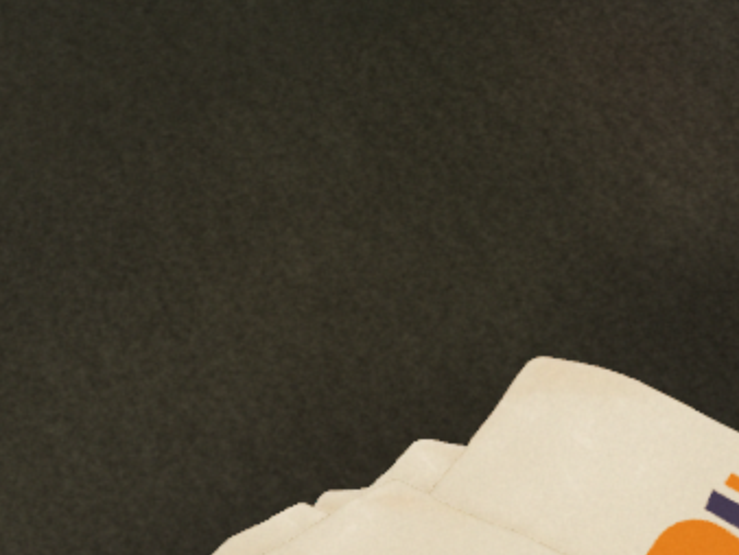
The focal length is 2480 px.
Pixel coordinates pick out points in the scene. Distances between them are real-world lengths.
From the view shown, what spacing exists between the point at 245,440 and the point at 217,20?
43.6cm

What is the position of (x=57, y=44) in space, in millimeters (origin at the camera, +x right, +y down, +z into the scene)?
(-269, -201, 2159)

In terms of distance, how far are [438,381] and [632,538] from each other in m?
0.956

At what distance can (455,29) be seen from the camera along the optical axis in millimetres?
2120

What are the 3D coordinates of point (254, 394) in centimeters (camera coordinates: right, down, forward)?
(-8.9, 9.0, 191.7)

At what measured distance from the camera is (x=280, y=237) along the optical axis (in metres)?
2.006

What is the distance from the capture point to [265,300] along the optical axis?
1970 mm

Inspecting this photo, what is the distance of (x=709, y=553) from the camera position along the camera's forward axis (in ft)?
3.088

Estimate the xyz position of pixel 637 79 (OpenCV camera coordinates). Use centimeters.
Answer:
(22.3, -16.5, 206.5)

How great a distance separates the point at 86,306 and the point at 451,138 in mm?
330

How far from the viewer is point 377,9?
214.3 centimetres

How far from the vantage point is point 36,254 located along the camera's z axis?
6.636 ft

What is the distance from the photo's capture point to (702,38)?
2.084 meters

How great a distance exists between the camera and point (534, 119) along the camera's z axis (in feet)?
6.730

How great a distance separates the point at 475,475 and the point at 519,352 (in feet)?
3.056

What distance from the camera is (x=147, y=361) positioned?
194.6cm

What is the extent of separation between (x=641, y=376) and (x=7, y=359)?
19.62 inches

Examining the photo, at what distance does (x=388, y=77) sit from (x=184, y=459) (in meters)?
0.403
